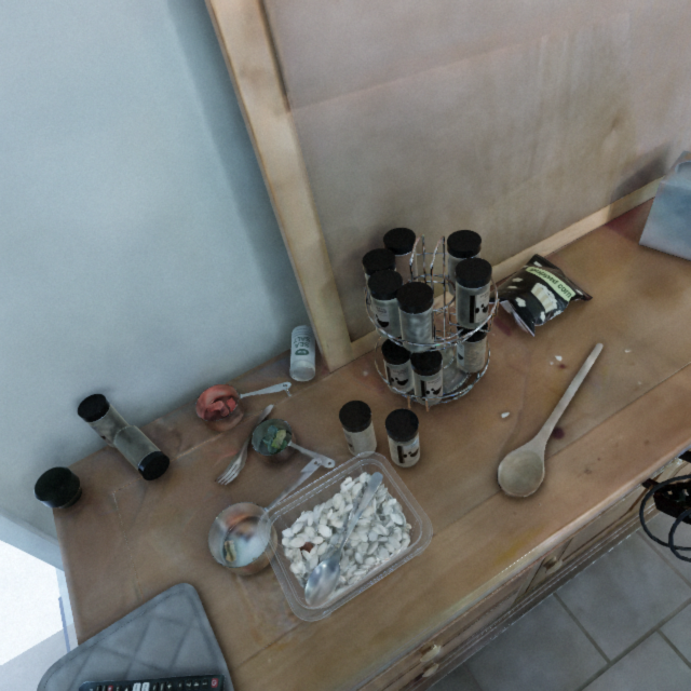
The clear plastic tub located at (271, 524) has a depth from the camera of 628 millimeters.
The metal spice rack located at (454, 375) is at a depth of 788 millimeters.
In camera coordinates, the metal cup located at (202, 412) has a depth of 818 millimeters.
A straight line from the clear plastic tub located at (271, 524) to the spot at pixel (229, 597) would be 112 millimeters long.
The camera's distance to the spot at pixel (607, 658) is greater than its distance to the spot at pixel (246, 598) by 620 millimeters.
Checking the spot at pixel (600, 86) against the spot at pixel (164, 590), the one with less depth is the spot at pixel (164, 590).
